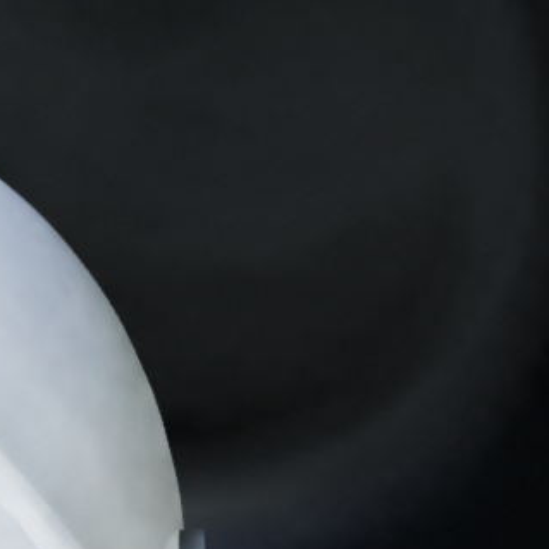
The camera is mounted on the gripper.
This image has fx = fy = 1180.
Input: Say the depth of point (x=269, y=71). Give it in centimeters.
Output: Roughly 24.8 cm.
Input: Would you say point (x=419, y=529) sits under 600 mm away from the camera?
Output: Yes.
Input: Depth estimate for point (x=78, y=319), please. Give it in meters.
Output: Roughly 0.130 m.
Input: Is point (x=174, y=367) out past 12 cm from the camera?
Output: Yes.
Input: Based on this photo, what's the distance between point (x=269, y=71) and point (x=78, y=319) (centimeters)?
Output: Roughly 12.8 cm.
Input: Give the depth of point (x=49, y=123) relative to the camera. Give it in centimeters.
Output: Roughly 26.0 cm.
